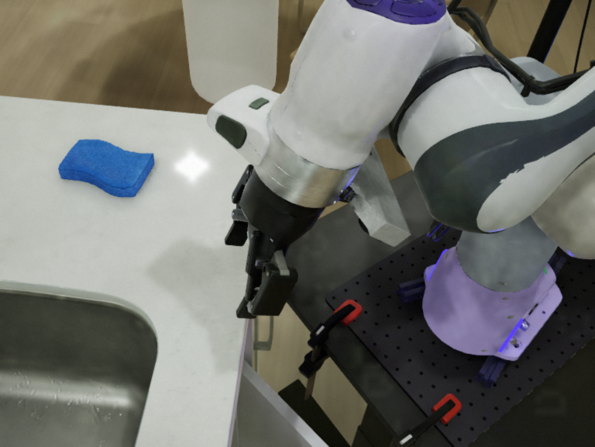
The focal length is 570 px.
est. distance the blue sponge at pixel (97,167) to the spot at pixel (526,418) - 70.8 centimeters
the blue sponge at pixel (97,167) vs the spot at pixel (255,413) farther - The spot at pixel (255,413)
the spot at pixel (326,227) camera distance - 103.6 centimeters
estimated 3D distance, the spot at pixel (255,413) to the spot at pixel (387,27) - 78.0 centimeters
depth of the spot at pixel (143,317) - 71.0 centimeters
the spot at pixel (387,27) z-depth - 36.3 centimeters
